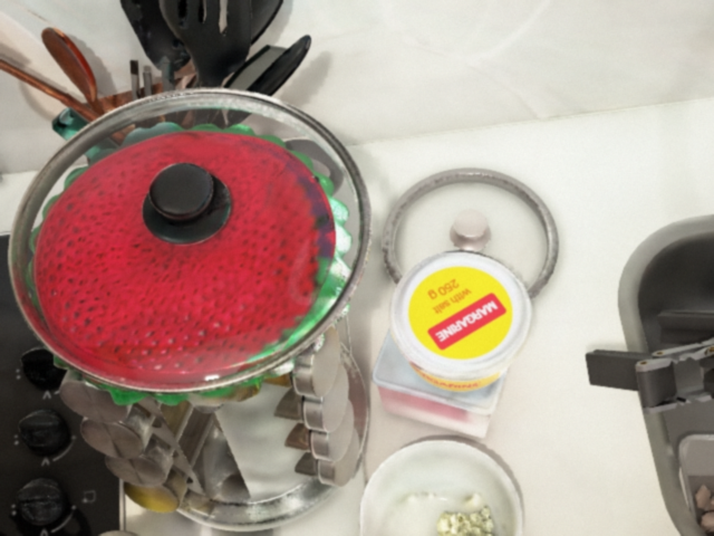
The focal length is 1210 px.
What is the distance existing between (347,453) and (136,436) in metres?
0.186

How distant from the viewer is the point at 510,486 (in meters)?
0.931

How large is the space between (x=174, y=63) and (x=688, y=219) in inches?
19.25

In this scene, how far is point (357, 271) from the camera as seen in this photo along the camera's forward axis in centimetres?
76.6

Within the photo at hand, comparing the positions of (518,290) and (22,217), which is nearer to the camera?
(22,217)

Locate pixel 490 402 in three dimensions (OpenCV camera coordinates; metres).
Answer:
(0.106, 0.107, 0.959)

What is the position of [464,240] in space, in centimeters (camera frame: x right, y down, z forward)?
(9.7, -2.5, 108.6)

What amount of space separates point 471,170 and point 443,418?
25.7 cm

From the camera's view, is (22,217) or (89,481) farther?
(89,481)

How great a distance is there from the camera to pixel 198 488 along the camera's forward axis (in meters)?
0.949

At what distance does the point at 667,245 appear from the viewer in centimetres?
110.4

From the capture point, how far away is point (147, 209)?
2.538 ft

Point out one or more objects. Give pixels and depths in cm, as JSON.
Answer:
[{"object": "black kitchen utensil", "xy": [288, 57], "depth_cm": 89.9}, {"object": "large glass lid", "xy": [180, 245], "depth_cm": 76.2}]

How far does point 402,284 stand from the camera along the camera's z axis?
3.136 feet

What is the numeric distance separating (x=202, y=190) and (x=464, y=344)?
0.271 metres

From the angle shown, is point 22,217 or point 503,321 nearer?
point 22,217

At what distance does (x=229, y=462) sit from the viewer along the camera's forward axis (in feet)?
3.191

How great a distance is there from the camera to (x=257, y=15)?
960 millimetres
